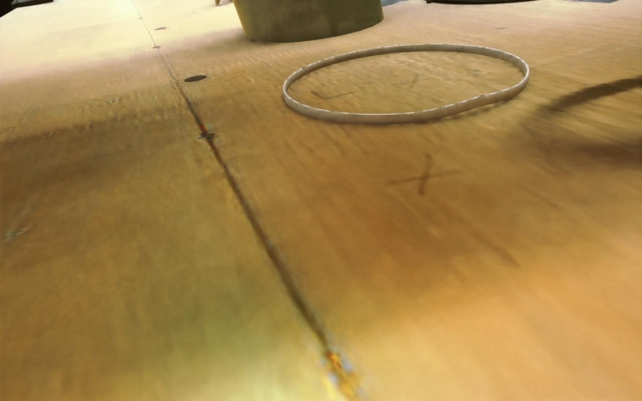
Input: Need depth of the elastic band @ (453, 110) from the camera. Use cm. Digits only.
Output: 12.5
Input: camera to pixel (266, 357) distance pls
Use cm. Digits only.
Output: 6.2
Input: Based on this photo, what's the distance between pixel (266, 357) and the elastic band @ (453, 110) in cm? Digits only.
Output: 8.7
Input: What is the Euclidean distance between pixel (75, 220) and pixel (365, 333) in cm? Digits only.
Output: 6.9
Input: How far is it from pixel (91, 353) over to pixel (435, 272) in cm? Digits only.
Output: 5.1
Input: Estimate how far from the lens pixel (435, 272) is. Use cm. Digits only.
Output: 7.3
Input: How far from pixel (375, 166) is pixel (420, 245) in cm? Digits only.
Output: 3.1
